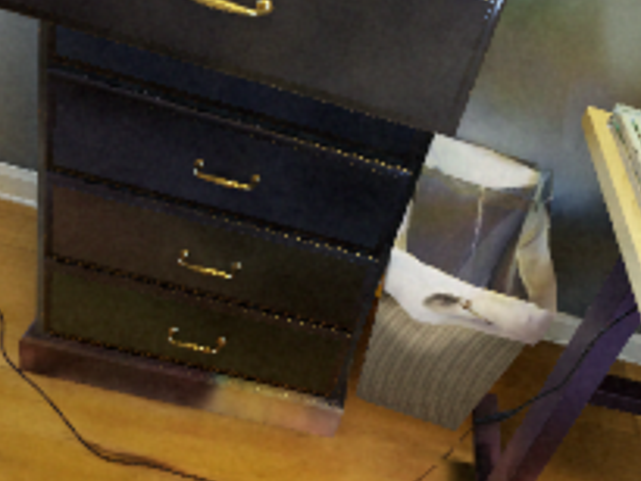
Between the spot at x=620, y=29 and the drawer seen at x=129, y=123, which is further from where the shot was taken? Reply in plain English. -> Between the spot at x=620, y=29 and the drawer seen at x=129, y=123, the one that lies farther from the camera is the spot at x=620, y=29.
Between the spot at x=60, y=292 and the spot at x=370, y=204, which is further from where the shot was taken? Reply in plain English. -> Between the spot at x=60, y=292 and the spot at x=370, y=204, the one that lies farther from the camera is the spot at x=60, y=292.
Between the bin seen at x=458, y=285 and the spot at x=379, y=420, which is further from where the shot was taken? Reply in plain English. -> Between the bin seen at x=458, y=285 and the spot at x=379, y=420, the one that lies farther from the camera is the spot at x=379, y=420.
Kindly provide the distance between the spot at x=273, y=445 and the drawer seen at x=129, y=123. Reply in plain English. -> The vector from the spot at x=273, y=445 to the drawer seen at x=129, y=123 has a length of 2.5ft.
Please report the distance between the lens and the spot at x=273, y=445. Reply in plain English. -> From where the picture was taken, the spot at x=273, y=445 is about 5.3ft away.
camera to the spot at x=414, y=220 distance pls
Reply in plain English. -> Along the camera's viewing axis, the spot at x=414, y=220 is 5.8ft out.
